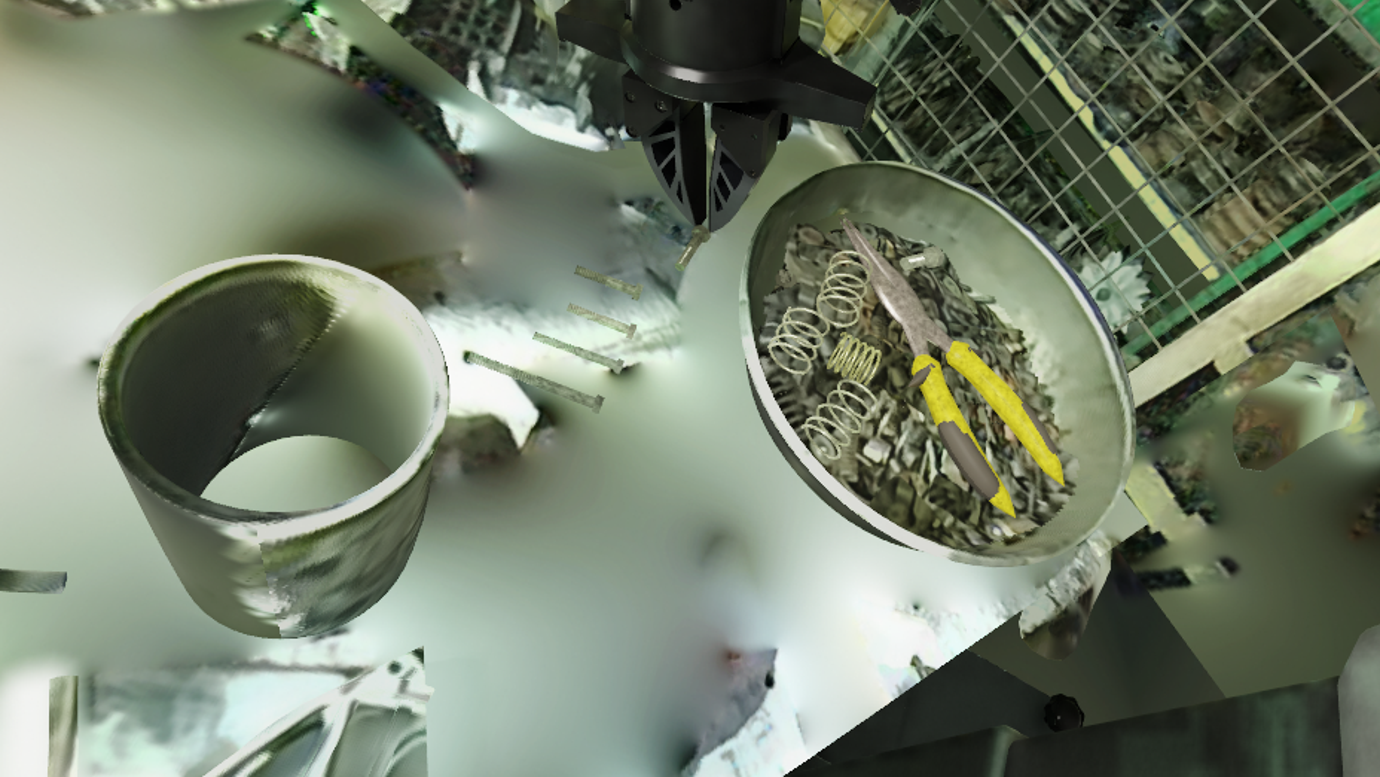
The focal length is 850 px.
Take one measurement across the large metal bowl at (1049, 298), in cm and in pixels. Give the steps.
True size ≈ 24.4 cm
Edges: (771, 207), (1094, 530)
Size in pixels = √((1094 − 771)² + (530 − 207)²) = 457 px
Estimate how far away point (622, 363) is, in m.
0.437
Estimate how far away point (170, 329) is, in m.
0.255
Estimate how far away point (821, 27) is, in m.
0.500
